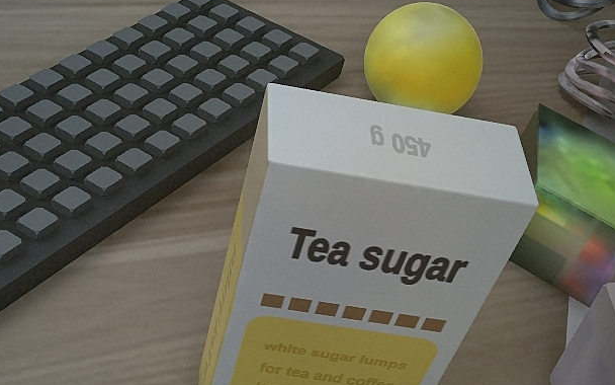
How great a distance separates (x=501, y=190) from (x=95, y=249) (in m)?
0.24

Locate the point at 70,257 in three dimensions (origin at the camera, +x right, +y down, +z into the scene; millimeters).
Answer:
(-115, 32, 454)

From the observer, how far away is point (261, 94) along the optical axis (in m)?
0.56

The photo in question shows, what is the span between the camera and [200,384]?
1.348ft

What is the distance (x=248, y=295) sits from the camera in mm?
330

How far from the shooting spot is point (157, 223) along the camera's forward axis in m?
0.49

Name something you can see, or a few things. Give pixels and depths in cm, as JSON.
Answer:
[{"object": "yellow ball", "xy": [428, 66], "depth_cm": 54.8}, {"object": "dark grey keyboard", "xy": [75, 185], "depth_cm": 47.2}]

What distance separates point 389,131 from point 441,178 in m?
0.03

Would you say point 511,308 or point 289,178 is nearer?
point 289,178

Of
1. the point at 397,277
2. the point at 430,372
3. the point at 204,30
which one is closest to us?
the point at 397,277

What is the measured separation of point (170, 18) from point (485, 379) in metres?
0.29

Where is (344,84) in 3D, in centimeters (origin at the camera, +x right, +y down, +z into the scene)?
(2.4, -7.0, 61.0)

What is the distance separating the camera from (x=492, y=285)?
32.4cm

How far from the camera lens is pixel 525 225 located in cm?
30.2

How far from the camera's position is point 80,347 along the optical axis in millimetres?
425

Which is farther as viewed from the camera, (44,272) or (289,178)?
(44,272)

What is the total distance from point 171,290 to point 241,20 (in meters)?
0.21

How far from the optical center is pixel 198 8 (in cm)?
60.0
